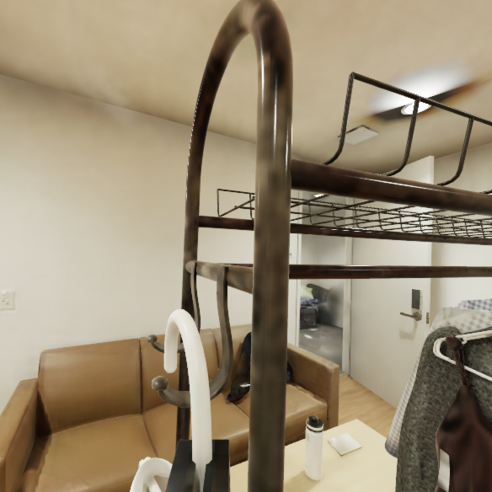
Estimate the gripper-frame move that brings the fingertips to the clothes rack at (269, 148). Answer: right: 3 centimeters; up: 13 centimeters; forward: 3 centimeters
